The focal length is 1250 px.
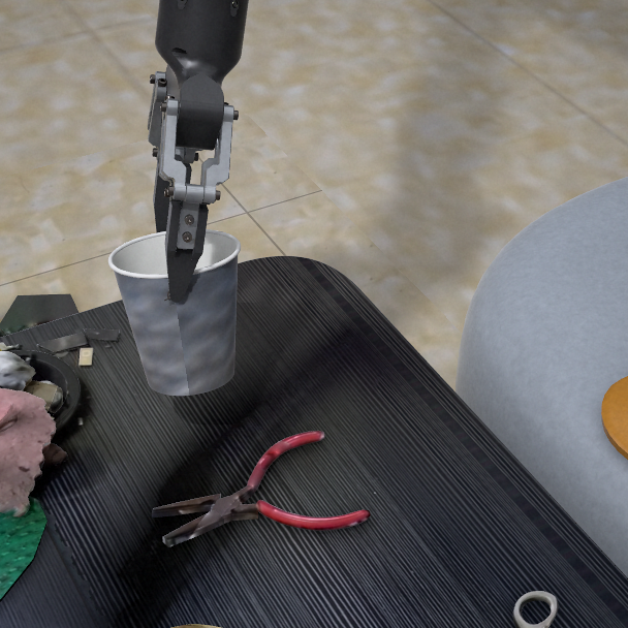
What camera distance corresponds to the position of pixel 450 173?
1.530 m

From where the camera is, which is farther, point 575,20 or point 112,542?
point 575,20

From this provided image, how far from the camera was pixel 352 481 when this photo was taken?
2.563 ft

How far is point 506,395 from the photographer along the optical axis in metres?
0.884

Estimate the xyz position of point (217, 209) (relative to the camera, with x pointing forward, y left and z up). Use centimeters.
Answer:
(145.8, 11.3, 12.3)

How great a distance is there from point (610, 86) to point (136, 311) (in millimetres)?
1143

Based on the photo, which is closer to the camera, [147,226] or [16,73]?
[147,226]

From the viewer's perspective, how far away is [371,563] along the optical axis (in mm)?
732

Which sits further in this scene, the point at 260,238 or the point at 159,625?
the point at 260,238

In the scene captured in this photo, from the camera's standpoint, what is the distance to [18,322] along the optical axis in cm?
128.6

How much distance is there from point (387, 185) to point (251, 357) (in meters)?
0.677

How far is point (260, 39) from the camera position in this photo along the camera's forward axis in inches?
70.22

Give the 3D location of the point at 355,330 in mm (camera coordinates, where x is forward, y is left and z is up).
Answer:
(894, -30, -11)

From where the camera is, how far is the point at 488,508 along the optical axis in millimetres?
767

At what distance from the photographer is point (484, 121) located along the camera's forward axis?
1.626 metres

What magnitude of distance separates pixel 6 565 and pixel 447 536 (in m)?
0.259

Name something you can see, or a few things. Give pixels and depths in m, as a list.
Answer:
- dark grey flat strip (52,344): 0.870 m
- red-handled pliers (222,512): 0.751 m
- white handled scissors (548,597): 0.711 m
- paper cup (200,332): 0.733 m

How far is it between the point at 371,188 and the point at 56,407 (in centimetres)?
73.5
